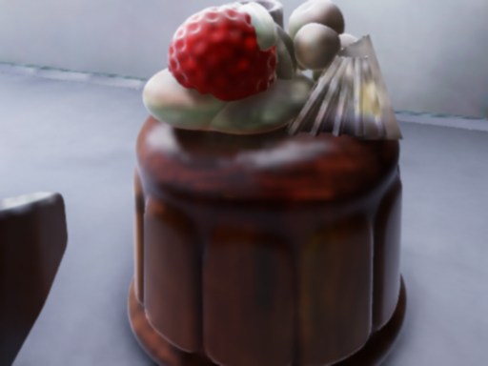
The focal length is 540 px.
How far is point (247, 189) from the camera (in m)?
0.083
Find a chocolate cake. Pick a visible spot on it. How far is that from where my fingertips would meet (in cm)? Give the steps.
Where the fingertips would meet: pixel (296, 222), depth ≈ 10.2 cm
Chocolate cake: pixel (236, 203), depth ≈ 8.3 cm
Ahead = object depth - fingertip depth = 8.3 - 10.2 = -1.9 cm
Right of the fingertips ≈ -1.1 cm
Down from the fingertips ≈ -0.4 cm
Distance = √(ahead² + right² + down²) = √((-1.9)² + (-1.1)² + (-0.4)²) = 2.2 cm
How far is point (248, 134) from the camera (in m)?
0.092
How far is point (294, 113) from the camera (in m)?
0.092
